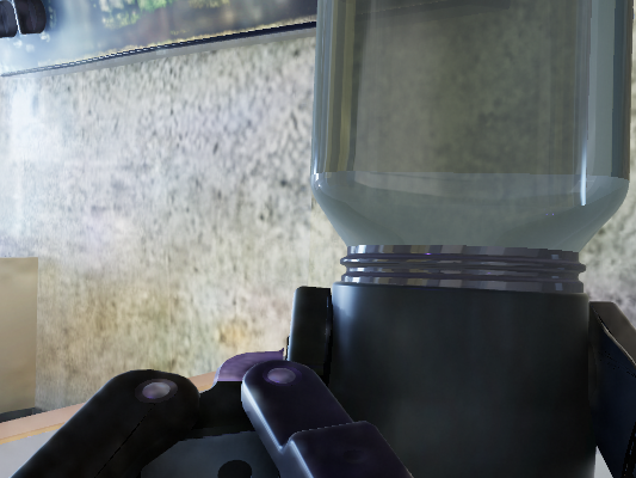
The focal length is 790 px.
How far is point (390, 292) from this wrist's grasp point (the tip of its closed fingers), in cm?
3.7

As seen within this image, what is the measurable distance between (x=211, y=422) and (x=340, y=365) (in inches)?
1.43

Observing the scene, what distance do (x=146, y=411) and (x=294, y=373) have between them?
2.3cm

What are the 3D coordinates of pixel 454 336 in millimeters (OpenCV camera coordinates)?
(23, 17, 135)

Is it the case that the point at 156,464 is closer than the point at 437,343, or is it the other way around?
the point at 156,464

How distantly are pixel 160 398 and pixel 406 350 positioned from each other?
44 millimetres

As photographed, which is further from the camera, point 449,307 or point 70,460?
point 449,307

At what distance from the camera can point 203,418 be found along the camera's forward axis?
0.119 meters

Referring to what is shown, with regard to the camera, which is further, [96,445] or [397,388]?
[397,388]

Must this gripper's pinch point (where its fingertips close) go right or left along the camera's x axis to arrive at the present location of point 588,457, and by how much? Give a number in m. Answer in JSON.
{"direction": "right", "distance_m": 0.020}

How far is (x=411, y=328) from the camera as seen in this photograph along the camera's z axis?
5.39 inches

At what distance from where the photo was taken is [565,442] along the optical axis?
136mm

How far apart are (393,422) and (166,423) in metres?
0.043

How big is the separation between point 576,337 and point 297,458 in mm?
68

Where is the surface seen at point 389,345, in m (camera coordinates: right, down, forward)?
(0.013, 0.019, 0.139)

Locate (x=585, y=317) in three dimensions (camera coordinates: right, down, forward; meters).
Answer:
(0.050, 0.015, 0.147)

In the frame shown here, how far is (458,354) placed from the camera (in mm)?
134

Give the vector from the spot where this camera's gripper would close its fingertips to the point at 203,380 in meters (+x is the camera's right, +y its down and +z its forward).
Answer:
(-0.084, 0.048, 0.208)

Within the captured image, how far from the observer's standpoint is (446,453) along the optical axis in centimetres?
13.2

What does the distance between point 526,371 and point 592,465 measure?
0.080 feet

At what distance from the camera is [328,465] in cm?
9.3

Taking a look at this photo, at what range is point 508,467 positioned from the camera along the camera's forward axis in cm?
13.2

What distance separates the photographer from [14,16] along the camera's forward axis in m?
1.017

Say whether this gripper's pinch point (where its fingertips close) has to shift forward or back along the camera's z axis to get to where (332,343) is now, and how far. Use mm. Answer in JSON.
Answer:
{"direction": "back", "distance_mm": 22}

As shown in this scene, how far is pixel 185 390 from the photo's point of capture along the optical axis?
4.61 inches
